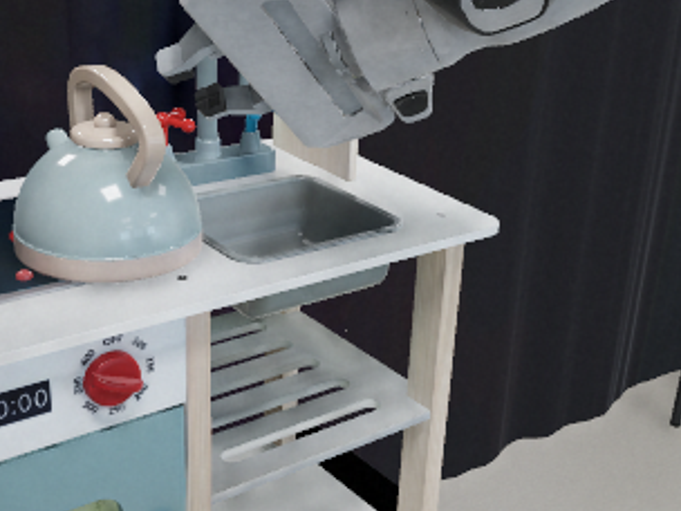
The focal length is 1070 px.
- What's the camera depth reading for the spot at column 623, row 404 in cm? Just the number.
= 220.3
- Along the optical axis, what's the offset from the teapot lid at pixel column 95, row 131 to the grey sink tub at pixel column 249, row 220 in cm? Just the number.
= 19.8
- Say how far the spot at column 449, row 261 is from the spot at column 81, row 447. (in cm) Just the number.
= 33.4
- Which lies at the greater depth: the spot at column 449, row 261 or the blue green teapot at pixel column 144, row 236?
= spot at column 449, row 261
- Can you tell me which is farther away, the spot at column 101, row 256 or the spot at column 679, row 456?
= spot at column 679, row 456
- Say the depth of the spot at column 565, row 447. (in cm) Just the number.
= 204.5
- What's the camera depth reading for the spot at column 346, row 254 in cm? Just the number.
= 81.9
